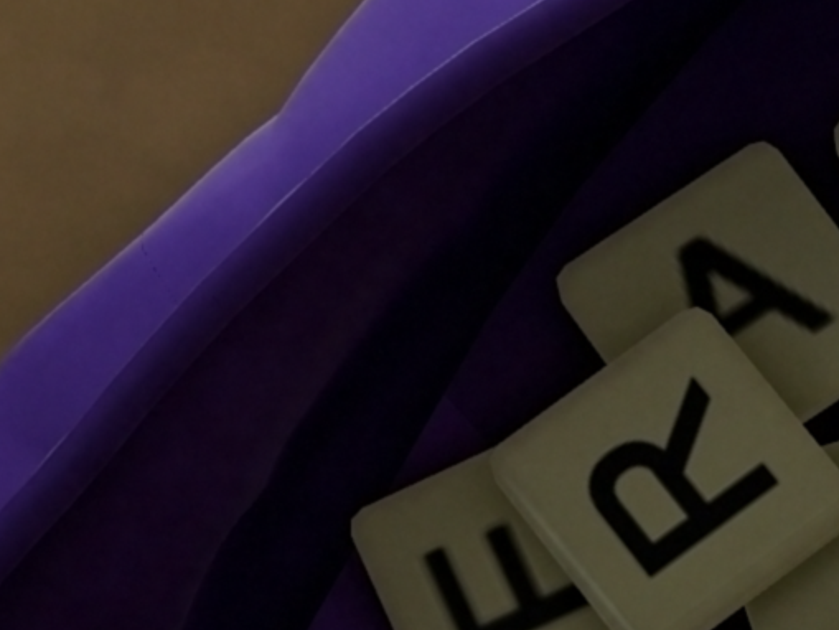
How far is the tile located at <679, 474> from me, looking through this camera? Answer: 27.1 centimeters.
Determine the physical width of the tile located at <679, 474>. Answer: 1.9 centimeters.
